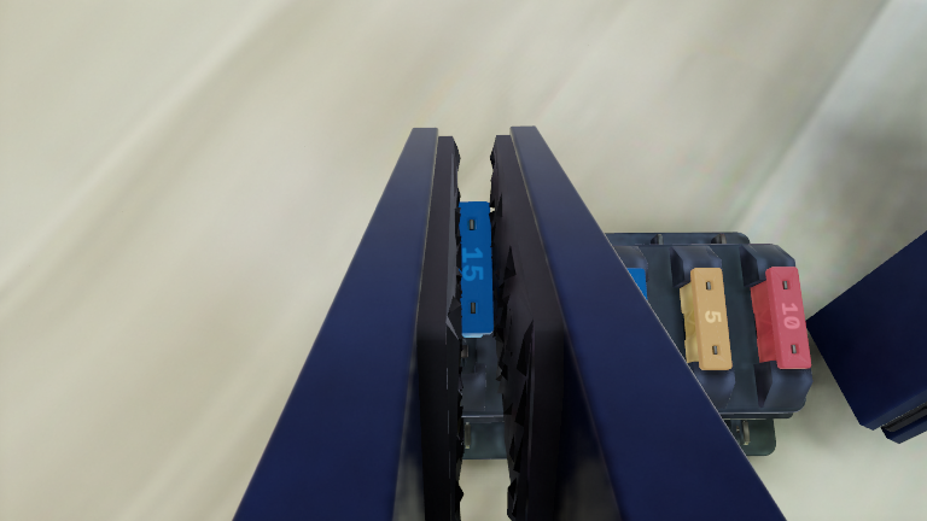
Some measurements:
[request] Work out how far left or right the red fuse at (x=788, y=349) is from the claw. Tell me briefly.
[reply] Around 0.058 metres to the right.
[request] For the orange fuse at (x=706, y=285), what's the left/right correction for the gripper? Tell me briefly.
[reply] 0.044 metres to the right, approximately.
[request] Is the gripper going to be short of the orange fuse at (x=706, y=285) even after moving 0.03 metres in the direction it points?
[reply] nope
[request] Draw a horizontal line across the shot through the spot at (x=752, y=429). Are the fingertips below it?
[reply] Nope.
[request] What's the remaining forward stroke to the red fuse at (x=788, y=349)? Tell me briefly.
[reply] Approximately 0.010 metres.
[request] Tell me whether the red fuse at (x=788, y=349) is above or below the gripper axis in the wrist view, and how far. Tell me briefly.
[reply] Nudge it 0.030 metres down.
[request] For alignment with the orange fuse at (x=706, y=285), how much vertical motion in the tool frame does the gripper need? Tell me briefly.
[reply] It's 0.021 metres down.
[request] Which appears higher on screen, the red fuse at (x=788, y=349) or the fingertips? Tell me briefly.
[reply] In the image, the fingertips appear higher than the red fuse at (x=788, y=349).
